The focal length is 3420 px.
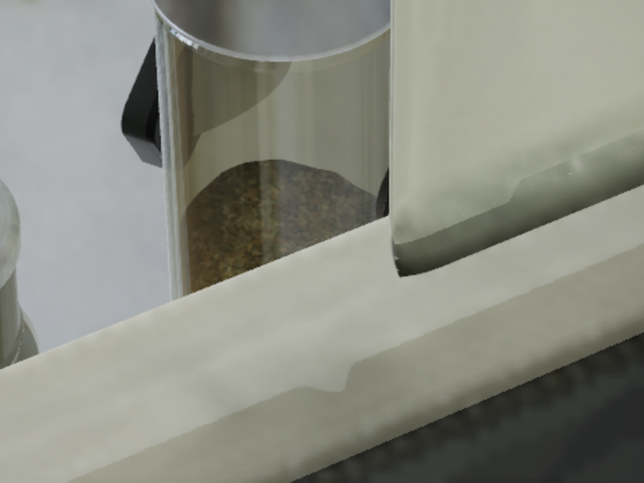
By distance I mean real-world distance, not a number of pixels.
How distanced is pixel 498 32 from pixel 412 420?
0.133 ft

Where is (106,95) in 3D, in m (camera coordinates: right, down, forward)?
(-0.047, -0.032, 0.743)

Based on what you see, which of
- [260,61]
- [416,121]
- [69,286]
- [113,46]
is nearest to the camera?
[416,121]

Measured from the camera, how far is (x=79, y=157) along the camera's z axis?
0.729 m

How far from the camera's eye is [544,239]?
14.27 inches

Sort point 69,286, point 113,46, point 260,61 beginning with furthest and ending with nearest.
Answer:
point 113,46 > point 69,286 > point 260,61

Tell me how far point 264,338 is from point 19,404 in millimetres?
26

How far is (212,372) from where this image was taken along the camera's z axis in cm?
34.8

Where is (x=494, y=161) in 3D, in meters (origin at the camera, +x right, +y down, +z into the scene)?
(0.017, -0.008, 0.344)

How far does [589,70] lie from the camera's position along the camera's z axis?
34.4cm

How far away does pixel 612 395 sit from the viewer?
1.167ft

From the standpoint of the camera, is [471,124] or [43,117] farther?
[43,117]

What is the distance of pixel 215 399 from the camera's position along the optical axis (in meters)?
0.345

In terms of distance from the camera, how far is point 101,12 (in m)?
0.764

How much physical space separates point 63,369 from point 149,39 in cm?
41.4

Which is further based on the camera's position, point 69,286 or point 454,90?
point 69,286

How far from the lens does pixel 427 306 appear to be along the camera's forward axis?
1.164ft

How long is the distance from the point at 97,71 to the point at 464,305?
1.318 ft

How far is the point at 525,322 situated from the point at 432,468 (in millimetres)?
19

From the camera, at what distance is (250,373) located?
34.8 centimetres

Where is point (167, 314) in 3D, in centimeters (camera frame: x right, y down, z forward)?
(-1.6, 0.8, 35.4)

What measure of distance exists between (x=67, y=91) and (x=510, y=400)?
407 mm

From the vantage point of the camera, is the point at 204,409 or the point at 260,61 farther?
the point at 260,61
